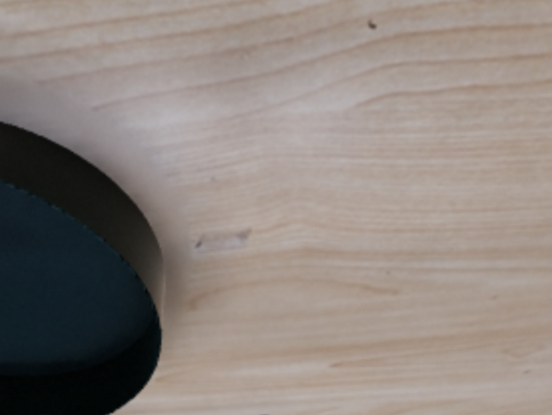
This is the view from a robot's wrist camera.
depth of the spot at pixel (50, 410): 17.0 centimeters
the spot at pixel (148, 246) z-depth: 13.1 centimeters
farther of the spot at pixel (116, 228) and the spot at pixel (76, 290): the spot at pixel (76, 290)
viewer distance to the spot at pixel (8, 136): 9.9 centimeters
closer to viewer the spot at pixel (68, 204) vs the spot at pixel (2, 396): the spot at pixel (68, 204)
